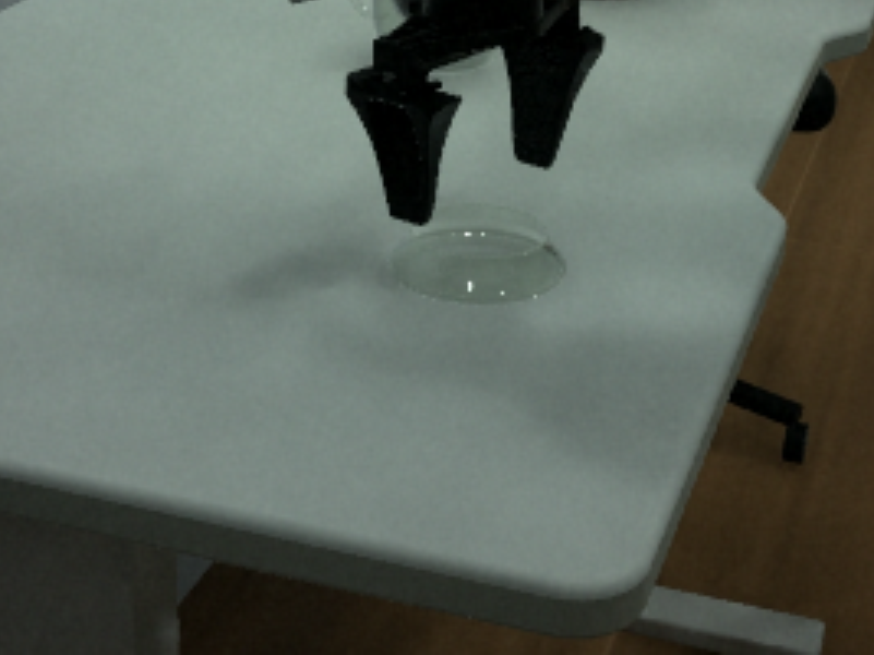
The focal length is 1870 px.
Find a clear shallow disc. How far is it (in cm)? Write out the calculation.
Location: (502, 263)
Edges: (389, 253), (558, 253)
Size in the image = 558 - 389 = 169 px
Actual size: about 8.5 cm
Distance from the camera = focal length * actual size / size in the image = 1870 * 8.5 / 169 = 94.1 cm
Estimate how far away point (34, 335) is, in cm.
87.3
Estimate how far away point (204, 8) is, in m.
1.391
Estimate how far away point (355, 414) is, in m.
0.809
